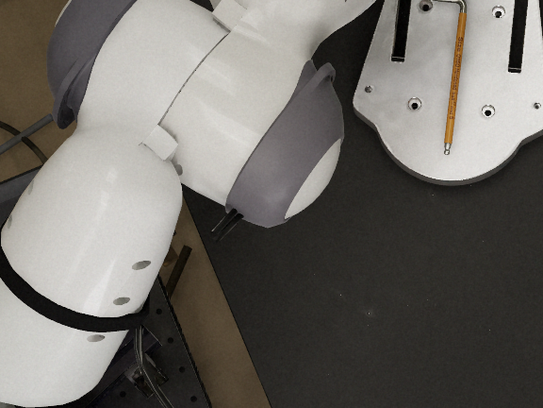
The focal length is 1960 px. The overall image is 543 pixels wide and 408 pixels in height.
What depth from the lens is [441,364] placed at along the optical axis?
6.024 ft

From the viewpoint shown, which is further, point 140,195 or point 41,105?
point 41,105

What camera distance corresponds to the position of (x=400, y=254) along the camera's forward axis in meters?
1.864

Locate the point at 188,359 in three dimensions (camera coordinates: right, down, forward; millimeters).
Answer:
(-78, 146, 1841)

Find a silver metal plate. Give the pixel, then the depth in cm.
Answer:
(528, 115), 186.5 cm

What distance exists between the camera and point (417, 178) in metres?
1.881

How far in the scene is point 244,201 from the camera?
4.336 ft

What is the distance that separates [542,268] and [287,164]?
1.982 ft

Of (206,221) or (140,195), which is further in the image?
(206,221)

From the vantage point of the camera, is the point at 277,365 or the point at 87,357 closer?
the point at 87,357

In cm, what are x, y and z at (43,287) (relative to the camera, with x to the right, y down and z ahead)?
(-15.1, 5.5, 129.7)

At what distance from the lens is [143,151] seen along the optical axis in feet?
4.259

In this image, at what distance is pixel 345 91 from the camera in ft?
6.257

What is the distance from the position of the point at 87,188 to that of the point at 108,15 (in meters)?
0.127

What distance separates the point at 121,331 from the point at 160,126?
143 millimetres

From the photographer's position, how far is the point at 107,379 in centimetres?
181.0

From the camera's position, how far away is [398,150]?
6.126ft

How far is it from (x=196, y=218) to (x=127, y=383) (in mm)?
174
